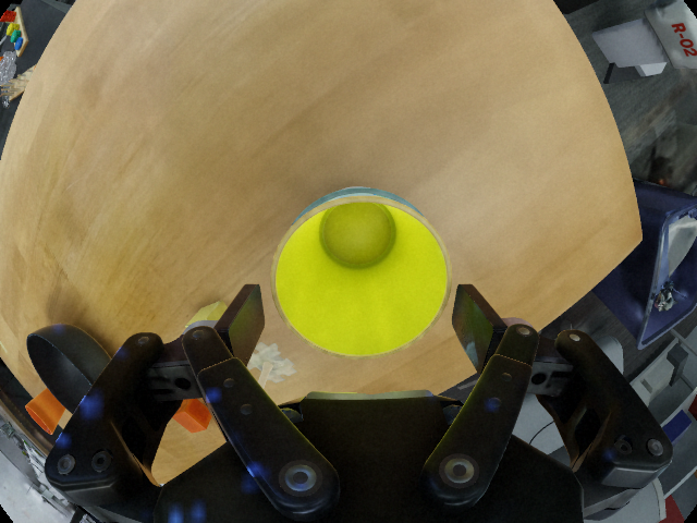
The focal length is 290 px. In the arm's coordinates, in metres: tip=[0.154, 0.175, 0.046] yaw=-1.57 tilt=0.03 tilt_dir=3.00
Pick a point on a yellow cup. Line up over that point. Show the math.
Yellow cup: pixel (399, 278)
Where the gripper would land: (356, 244)
Error right in the picture ≈ 0.025 m
Error up in the picture ≈ -0.010 m
Picture right, in the arm's axes = (cos(yaw), sin(yaw)) = (cos(-1.57), sin(-1.57)) = (0.001, -1.000)
Picture up, in the arm's axes = (-sin(yaw), cos(yaw)) = (1.000, 0.001)
Move = error right × picture right + error up × picture up = 0.025 × (0.001, -1.000) + (-0.010) × (1.000, 0.001) = (-0.010, -0.025) m
Goal = tip + move = (0.154, 0.175) + (-0.010, -0.025) = (0.144, 0.150) m
Length of the move = √((-0.010)² + (-0.025)²) = 0.027 m
Lined up to begin with (within 0.02 m)? 0.027 ≥ 0.02, so no
